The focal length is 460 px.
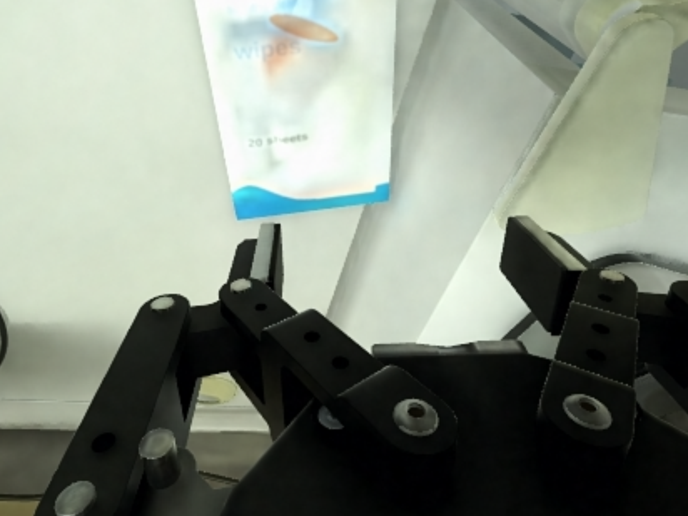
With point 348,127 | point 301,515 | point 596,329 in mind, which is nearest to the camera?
point 301,515

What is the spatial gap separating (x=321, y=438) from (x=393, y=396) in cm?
1.5

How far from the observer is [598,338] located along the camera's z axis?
0.095 metres

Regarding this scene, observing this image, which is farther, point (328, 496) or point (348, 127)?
point (348, 127)

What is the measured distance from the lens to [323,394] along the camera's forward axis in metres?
0.082

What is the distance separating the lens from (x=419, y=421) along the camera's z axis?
71mm

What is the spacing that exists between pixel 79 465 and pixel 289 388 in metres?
0.040

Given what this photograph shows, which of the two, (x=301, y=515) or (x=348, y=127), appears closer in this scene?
(x=301, y=515)

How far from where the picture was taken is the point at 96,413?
3.24 inches

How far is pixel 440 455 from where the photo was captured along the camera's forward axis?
6.9 centimetres

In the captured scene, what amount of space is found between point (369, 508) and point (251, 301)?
0.054 m

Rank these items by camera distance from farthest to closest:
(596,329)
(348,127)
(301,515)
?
1. (348,127)
2. (596,329)
3. (301,515)

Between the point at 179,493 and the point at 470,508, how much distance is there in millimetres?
45

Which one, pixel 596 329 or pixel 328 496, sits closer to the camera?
pixel 328 496

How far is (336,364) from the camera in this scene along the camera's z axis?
0.086 metres

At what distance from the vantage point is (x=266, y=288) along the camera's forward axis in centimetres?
11.6

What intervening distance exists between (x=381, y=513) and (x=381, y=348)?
0.035m

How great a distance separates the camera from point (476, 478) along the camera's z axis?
76mm

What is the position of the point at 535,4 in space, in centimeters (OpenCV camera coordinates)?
(9.8, -13.2, 23.5)

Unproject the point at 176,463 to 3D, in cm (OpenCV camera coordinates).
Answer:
(-2.8, 3.4, 7.9)

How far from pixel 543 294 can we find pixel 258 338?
8.5 centimetres

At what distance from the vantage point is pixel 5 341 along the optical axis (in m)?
0.455

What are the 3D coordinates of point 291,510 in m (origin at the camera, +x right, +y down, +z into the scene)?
(-0.008, 0.035, 0.070)
